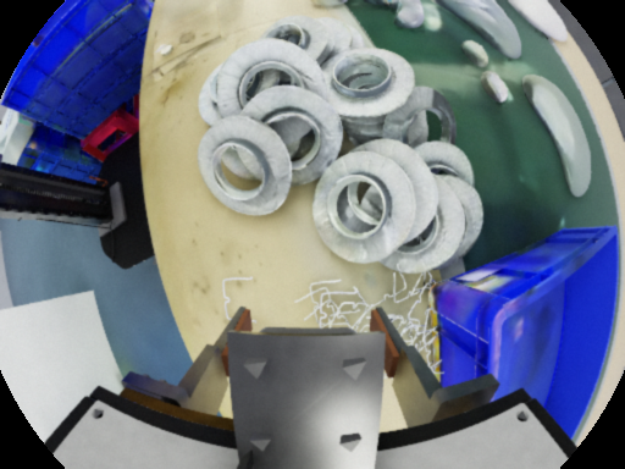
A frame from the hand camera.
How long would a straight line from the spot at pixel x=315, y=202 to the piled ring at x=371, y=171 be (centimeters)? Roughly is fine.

8 cm

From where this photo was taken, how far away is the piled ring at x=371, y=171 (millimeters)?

242 mm

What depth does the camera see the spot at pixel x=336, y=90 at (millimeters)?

243 mm

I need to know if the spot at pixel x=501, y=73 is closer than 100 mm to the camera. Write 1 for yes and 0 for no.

0

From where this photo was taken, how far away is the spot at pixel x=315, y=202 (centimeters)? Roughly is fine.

29 cm

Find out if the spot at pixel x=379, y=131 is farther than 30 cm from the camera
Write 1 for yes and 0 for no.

0

